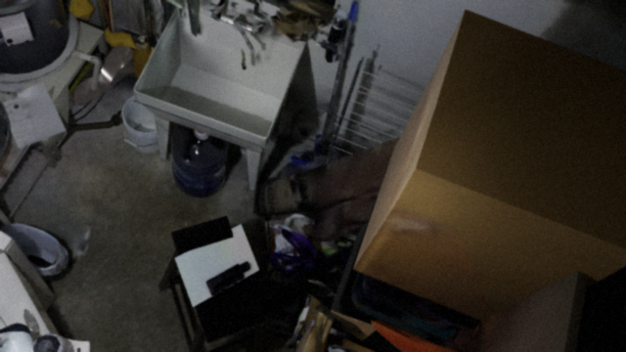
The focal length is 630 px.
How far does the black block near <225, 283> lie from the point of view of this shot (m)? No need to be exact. 2.5 m.
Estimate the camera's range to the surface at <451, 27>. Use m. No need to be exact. 2.5 m.
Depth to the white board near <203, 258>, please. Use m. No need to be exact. 2.5 m.
